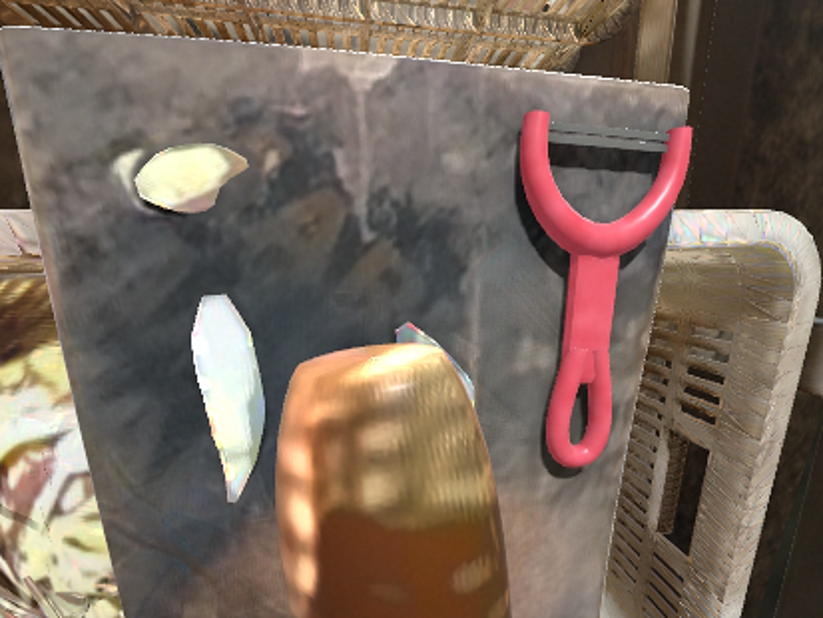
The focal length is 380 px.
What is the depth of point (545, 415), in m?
0.165
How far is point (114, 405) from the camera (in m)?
0.128
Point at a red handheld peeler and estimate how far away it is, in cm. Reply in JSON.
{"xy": [586, 300], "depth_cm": 14.7}
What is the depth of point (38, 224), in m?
0.112
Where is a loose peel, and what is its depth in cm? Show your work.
Position in the image: (218, 315)
Edge pixels: (210, 295), (250, 472)
Span in pixels = sqrt((250 - 210)**2 + (472 - 295)**2) = 181 px
Actual span ~ 6.5 cm
Depth = focal length * actual span / span in pixels = 380 * 6.5 / 181 = 13.6 cm
